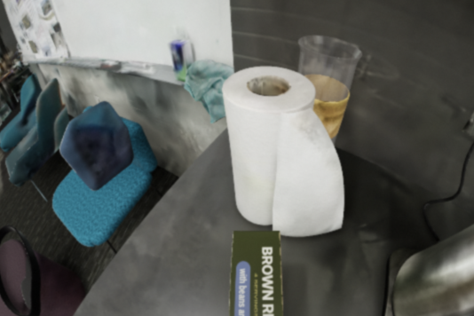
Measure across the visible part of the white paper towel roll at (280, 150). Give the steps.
Real size ≈ 11.2 cm
Edges: (231, 157), (333, 144)
Size in pixels = √((333 − 231)² + (157 − 144)²) = 103 px
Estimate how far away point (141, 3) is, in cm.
52.1
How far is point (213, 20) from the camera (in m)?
0.50
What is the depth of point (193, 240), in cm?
33.2
